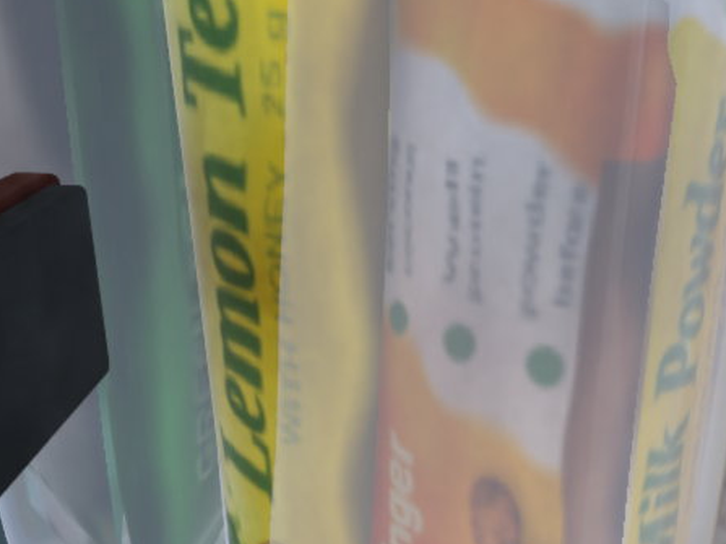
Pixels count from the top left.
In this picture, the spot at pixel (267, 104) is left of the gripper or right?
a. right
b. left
b
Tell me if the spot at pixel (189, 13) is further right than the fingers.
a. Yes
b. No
b
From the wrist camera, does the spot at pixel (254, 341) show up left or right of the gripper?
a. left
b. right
a
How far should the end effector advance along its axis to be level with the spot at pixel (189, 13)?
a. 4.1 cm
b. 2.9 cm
b
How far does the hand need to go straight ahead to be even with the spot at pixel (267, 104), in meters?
0.021 m
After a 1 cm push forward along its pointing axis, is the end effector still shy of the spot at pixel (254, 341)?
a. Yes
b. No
a
